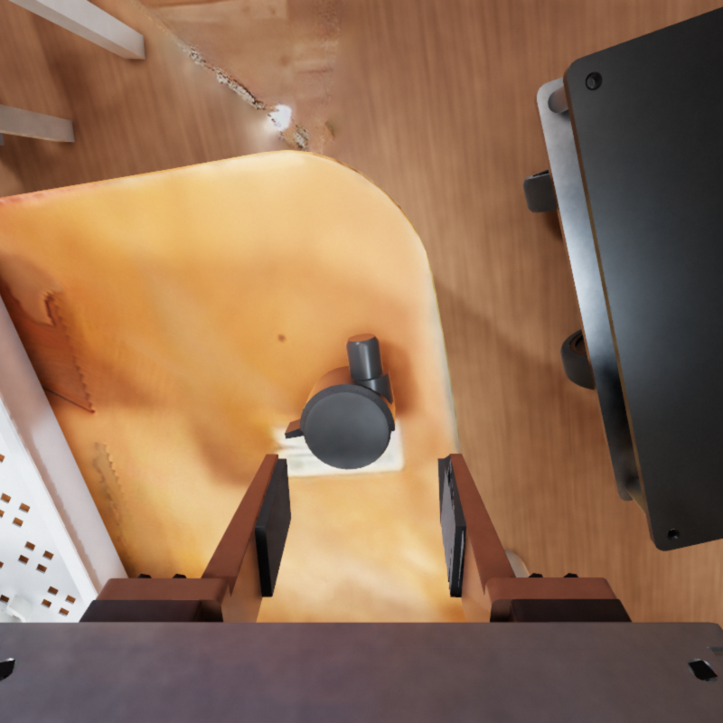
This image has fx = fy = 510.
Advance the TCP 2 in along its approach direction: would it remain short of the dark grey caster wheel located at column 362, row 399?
No.

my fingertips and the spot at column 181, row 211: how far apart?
Approximately 5.1 in.

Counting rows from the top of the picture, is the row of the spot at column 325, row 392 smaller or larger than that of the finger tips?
Smaller.

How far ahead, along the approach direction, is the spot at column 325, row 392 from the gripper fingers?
Approximately 1.2 in.

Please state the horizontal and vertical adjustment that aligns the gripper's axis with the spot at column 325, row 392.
Left 0.6 in; up 0.9 in.

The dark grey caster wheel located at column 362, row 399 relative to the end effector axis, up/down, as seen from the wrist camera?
Up 0.8 in.

